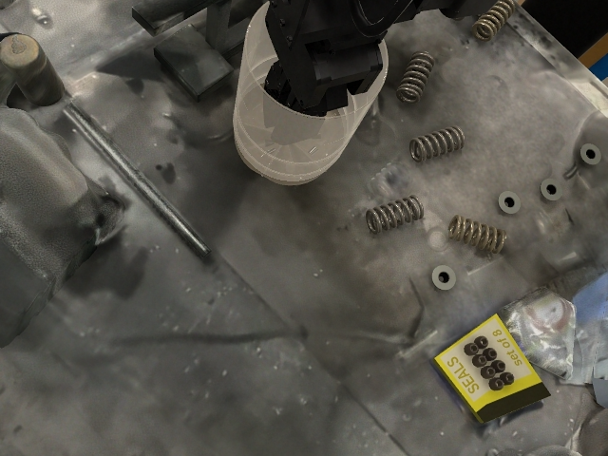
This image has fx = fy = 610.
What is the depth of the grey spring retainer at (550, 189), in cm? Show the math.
True span: about 2.5 cm
Opposite edges: (542, 181), (559, 198)
Apparent span = sqrt((559 - 542)^2 + (198 - 181)^2) = 24 px
Distance from the camera = focal length * true span / apparent span = 610 * 2.5 / 24 = 63.5 cm
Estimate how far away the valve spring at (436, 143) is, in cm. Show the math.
True span: about 5.7 cm
Opposite edges: (410, 152), (464, 134)
Apparent span = sqrt((464 - 410)^2 + (152 - 134)^2) = 57 px
Distance from the camera = focal length * true span / apparent span = 610 * 5.7 / 57 = 61.0 cm
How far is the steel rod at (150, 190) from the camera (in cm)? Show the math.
True span: about 19.7 cm
Opposite edges: (70, 102), (207, 254)
Apparent span = sqrt((207 - 70)^2 + (254 - 102)^2) = 205 px
Distance from the camera = focal length * true span / apparent span = 610 * 19.7 / 205 = 58.6 cm
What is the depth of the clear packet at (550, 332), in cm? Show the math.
True span: about 7.8 cm
Opposite edges: (525, 294), (571, 363)
Apparent span = sqrt((571 - 525)^2 + (363 - 294)^2) = 83 px
Distance from the camera = focal length * true span / apparent span = 610 * 7.8 / 83 = 57.3 cm
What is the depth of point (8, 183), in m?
0.533
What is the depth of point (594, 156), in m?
0.677
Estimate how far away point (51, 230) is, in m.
0.534
